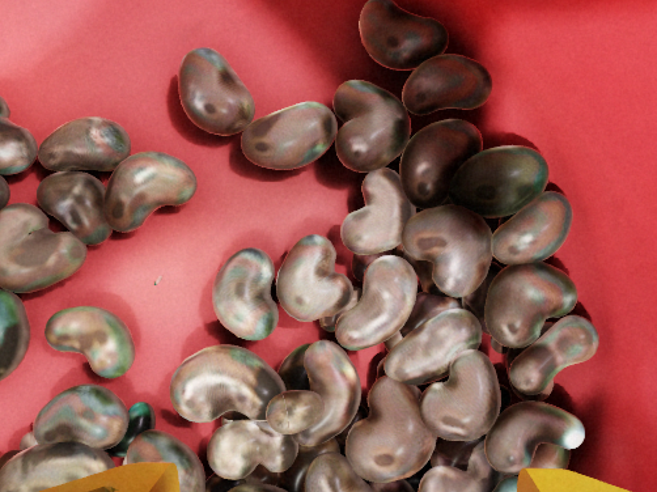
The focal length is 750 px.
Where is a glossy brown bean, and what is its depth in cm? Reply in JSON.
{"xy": [371, 106], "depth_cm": 24.5}
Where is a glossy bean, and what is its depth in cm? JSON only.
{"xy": [219, 101], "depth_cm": 24.9}
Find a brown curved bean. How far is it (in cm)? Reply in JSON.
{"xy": [33, 250], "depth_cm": 24.2}
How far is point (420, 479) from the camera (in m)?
0.23
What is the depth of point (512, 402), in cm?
24.0
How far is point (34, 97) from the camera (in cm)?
27.4
